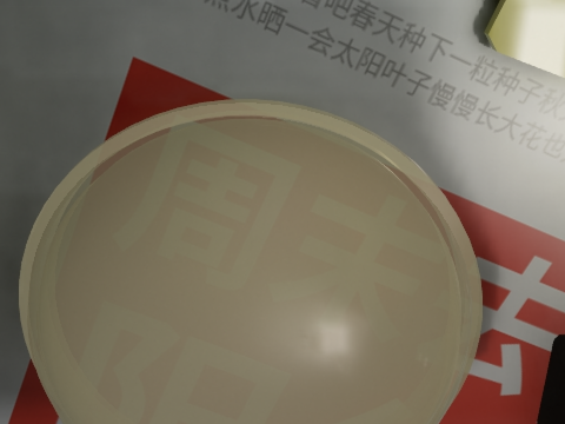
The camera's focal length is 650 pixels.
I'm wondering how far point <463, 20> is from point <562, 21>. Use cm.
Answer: 1.0 centimetres
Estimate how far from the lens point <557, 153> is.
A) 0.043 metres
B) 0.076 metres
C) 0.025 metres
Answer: B
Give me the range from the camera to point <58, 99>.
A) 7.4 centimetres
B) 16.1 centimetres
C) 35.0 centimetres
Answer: A
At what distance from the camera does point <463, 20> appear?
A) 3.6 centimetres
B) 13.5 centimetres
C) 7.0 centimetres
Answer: C
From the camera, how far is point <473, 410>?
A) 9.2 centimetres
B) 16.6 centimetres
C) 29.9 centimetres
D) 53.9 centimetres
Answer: A
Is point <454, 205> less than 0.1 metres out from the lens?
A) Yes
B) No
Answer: A
